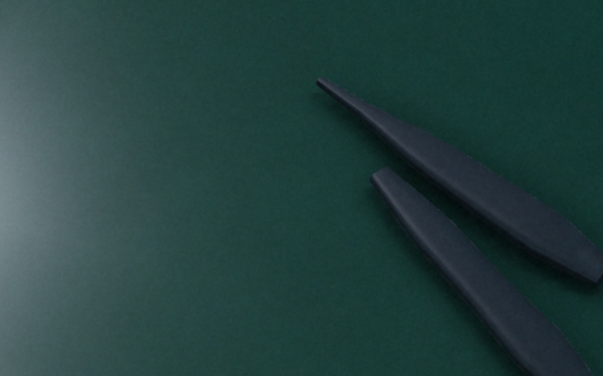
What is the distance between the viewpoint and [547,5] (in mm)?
341

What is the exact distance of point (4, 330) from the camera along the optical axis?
0.302m

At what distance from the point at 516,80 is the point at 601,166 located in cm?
3.0

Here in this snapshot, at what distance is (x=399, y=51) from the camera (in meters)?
0.337

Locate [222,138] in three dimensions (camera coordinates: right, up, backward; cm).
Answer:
(-1.7, 1.1, -32.7)

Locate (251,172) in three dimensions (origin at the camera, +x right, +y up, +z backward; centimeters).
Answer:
(-1.1, 0.3, -32.0)

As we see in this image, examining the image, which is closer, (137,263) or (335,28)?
(137,263)

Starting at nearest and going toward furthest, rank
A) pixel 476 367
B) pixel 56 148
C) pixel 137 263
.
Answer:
pixel 476 367
pixel 137 263
pixel 56 148

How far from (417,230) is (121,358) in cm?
6.5

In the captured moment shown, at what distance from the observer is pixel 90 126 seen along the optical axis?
33.4cm

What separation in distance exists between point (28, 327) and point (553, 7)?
5.46 inches

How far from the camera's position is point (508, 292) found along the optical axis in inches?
11.37

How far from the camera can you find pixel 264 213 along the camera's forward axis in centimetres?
31.3

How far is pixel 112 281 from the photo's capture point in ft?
1.006

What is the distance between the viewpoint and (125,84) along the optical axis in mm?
341

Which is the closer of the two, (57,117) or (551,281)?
(551,281)

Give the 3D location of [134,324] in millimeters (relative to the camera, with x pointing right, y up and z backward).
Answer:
(-34, -28, -299)

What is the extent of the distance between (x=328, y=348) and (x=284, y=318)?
12mm

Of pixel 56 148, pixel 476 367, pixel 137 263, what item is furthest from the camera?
pixel 56 148

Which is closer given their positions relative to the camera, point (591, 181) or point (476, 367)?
point (476, 367)

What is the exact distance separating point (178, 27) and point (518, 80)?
0.266 feet

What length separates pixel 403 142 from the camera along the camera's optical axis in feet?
1.030
